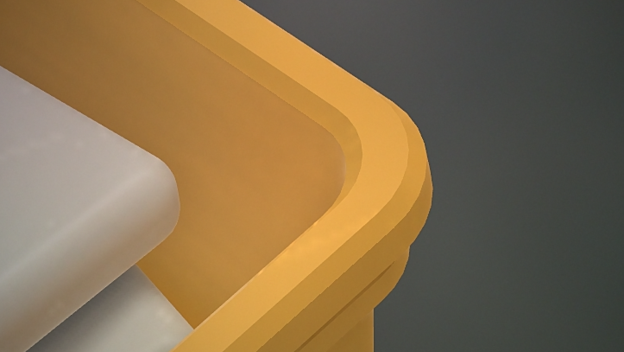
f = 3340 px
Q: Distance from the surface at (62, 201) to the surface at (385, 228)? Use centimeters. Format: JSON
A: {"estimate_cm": 5.9}
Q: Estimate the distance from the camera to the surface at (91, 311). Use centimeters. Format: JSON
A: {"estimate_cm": 55.1}
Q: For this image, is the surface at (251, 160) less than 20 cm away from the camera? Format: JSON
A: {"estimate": false}
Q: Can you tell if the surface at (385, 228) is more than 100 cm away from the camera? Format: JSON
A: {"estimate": false}
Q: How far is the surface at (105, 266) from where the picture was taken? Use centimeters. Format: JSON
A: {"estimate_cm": 54.1}
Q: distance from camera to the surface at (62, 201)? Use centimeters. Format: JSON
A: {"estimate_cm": 54.0}
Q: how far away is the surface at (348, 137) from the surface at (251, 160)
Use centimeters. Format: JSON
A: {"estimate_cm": 3.4}
